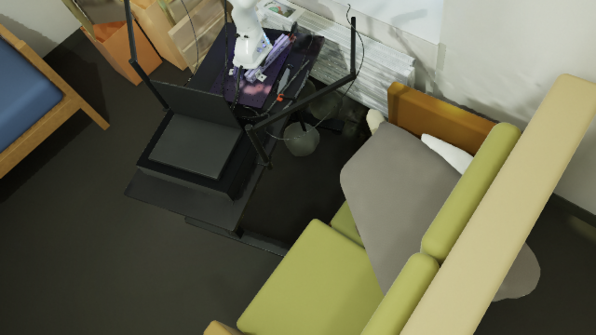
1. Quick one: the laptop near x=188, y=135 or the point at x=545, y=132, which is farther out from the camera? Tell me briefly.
It would be the laptop near x=188, y=135.
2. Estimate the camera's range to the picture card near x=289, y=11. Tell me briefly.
Depth: 2.52 m.
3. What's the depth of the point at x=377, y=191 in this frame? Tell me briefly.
Its depth is about 1.96 m.
